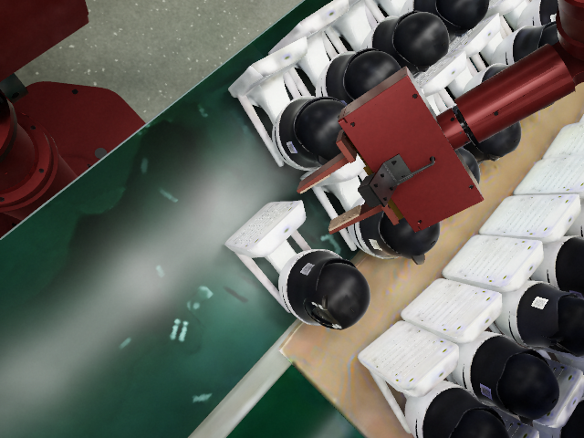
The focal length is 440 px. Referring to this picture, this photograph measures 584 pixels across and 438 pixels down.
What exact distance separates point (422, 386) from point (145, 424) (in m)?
0.371

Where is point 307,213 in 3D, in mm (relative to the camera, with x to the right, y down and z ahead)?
(24, -8, 702)

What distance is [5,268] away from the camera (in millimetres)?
575

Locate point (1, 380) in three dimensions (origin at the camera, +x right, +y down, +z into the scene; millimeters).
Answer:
(-367, 205, 558)

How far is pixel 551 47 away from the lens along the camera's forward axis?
36.0 centimetres

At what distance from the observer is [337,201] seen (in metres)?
0.719

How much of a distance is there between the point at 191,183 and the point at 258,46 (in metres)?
0.252

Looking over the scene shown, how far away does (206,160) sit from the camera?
0.667 m

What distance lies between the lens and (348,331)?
67.3 centimetres

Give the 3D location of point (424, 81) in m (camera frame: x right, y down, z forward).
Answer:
(0.197, -0.203, 0.655)

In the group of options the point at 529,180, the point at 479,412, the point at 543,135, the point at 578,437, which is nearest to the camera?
the point at 479,412

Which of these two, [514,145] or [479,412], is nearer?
[479,412]

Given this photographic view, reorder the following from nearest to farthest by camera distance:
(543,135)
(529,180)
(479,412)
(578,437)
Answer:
(479,412) < (578,437) < (529,180) < (543,135)

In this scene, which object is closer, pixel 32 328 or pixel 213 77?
pixel 32 328

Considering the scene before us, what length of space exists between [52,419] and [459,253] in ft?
2.082

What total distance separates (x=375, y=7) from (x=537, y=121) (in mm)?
370

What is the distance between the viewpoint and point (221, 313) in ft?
2.117

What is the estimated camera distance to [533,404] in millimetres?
565

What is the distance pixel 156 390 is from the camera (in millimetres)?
608

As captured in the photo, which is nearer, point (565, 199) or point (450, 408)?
point (450, 408)

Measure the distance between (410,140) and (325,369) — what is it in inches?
15.41

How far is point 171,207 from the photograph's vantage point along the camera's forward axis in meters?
0.644

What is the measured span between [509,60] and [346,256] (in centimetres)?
43.6
